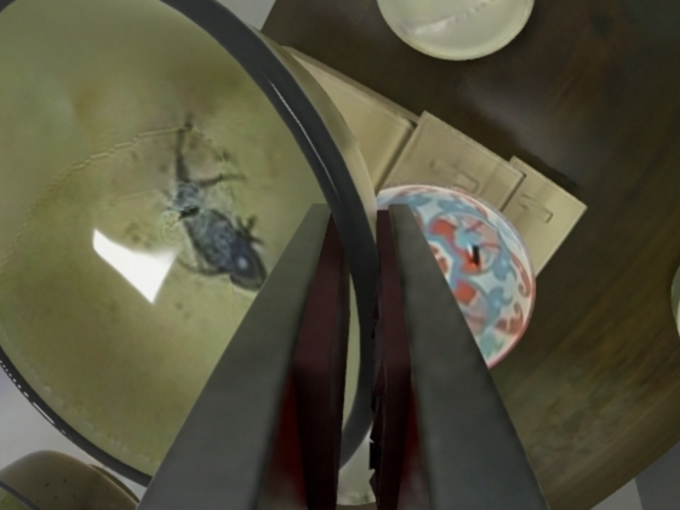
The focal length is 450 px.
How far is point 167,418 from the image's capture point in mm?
110

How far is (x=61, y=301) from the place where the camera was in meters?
0.114

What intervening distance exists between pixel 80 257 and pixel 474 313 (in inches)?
8.26

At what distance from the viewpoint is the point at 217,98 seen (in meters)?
0.092

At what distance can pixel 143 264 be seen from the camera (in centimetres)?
12.1

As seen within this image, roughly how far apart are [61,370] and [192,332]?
4.1 cm

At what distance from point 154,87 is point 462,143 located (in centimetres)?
18.5

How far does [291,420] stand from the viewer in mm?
34

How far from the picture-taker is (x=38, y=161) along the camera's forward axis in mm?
101

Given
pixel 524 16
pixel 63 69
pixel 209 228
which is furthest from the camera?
pixel 524 16

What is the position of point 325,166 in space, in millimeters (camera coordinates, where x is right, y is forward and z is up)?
(-2, 48, 10)

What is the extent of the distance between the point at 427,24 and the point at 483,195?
150 millimetres

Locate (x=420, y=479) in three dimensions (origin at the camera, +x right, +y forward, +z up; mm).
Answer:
(5, 26, -15)

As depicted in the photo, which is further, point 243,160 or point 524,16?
point 524,16

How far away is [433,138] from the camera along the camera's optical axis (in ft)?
0.794

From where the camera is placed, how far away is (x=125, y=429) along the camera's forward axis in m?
0.105

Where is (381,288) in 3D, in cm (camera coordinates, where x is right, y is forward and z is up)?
(0.4, 4.7, -0.4)

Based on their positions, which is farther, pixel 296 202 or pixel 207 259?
pixel 207 259

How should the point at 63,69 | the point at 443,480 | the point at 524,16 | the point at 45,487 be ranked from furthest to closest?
the point at 524,16, the point at 45,487, the point at 63,69, the point at 443,480

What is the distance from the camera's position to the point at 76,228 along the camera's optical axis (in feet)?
0.378

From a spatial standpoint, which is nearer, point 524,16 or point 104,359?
point 104,359

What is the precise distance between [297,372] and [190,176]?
3.47 inches

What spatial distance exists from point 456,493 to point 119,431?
0.111 meters
